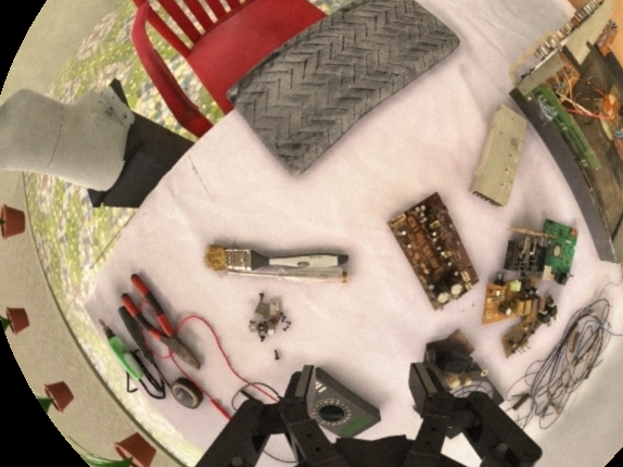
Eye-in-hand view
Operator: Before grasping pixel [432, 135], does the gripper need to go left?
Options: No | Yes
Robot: No
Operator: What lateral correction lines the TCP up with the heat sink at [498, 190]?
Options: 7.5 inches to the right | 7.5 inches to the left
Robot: 7.5 inches to the right
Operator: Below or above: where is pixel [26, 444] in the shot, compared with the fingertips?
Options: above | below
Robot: below
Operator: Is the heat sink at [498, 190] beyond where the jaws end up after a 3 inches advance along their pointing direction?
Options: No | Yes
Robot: Yes
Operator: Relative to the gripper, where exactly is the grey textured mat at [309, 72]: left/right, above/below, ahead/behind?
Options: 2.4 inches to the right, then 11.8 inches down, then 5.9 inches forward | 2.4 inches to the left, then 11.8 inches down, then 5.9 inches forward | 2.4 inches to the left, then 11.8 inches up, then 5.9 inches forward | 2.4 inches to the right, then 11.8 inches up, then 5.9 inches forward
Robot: 2.4 inches to the left, then 11.8 inches up, then 5.9 inches forward
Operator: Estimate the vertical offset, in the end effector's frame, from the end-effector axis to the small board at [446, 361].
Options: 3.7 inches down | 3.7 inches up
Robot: 3.7 inches down
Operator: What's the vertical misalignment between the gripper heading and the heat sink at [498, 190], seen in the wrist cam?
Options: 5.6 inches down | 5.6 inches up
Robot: 5.6 inches up
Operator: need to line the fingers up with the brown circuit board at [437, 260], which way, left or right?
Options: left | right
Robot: right
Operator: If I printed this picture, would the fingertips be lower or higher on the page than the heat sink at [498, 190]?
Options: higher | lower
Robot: lower
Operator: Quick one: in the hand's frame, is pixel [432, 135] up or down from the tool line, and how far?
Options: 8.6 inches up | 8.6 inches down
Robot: 8.6 inches up
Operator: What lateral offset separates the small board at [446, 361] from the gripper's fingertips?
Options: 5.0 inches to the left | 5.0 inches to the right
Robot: 5.0 inches to the right
